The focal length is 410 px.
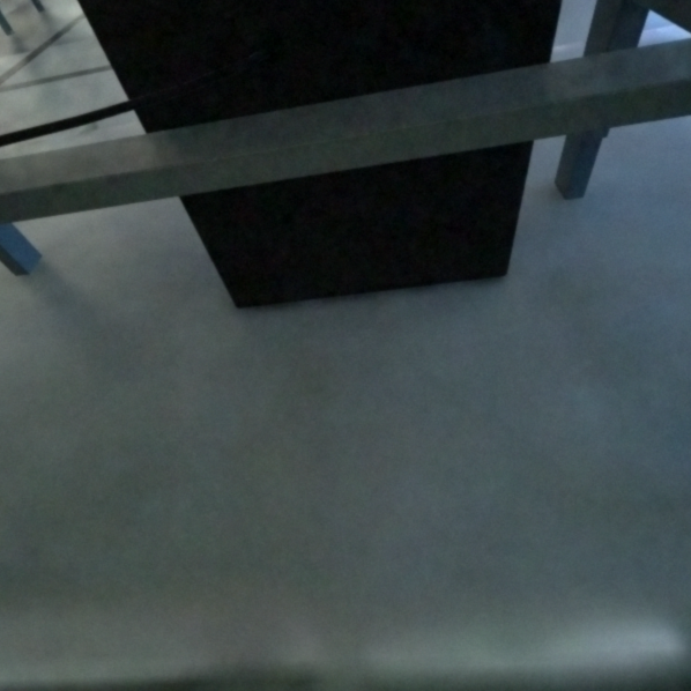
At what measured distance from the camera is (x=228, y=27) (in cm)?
39.2

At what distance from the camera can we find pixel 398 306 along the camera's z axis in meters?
0.64

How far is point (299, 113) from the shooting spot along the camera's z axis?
1.294 feet

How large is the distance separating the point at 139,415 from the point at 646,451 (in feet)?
2.08

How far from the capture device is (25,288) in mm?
821

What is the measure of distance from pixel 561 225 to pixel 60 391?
0.85 metres

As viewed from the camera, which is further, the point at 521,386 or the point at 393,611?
the point at 521,386

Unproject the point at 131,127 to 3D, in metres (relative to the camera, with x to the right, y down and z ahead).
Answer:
(-0.658, -0.669, 1.282)

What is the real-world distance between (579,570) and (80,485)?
1.898 ft

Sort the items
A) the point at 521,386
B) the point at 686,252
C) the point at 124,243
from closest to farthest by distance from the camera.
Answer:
the point at 521,386 → the point at 686,252 → the point at 124,243

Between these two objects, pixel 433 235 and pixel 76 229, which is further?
pixel 76 229

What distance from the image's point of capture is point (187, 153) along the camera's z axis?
1.244 feet

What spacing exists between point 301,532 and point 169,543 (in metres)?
0.15

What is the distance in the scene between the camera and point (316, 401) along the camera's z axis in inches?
21.60

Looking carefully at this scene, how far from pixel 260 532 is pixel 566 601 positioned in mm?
310

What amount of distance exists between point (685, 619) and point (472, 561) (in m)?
0.18

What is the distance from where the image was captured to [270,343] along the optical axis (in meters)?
0.63

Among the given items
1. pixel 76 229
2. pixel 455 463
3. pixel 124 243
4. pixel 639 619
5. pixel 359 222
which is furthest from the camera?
pixel 76 229

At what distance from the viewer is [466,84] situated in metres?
0.38

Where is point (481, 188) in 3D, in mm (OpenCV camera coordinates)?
(172, -198, 520)

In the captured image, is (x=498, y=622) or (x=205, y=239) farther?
(x=205, y=239)

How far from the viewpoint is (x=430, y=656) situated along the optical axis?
36.0 cm

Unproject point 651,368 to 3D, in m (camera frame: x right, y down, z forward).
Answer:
(0.379, 0.028, 0.503)
